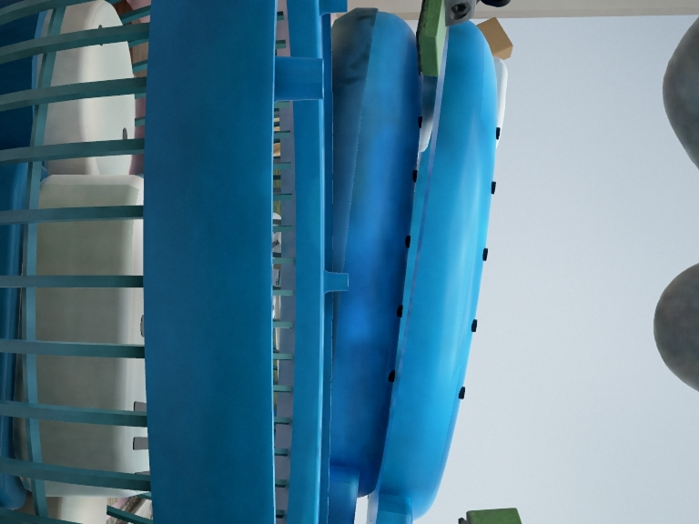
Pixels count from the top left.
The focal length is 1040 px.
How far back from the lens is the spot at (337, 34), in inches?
About 20.0 in

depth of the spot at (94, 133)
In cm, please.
About 29.2 cm

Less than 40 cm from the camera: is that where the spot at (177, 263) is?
Yep

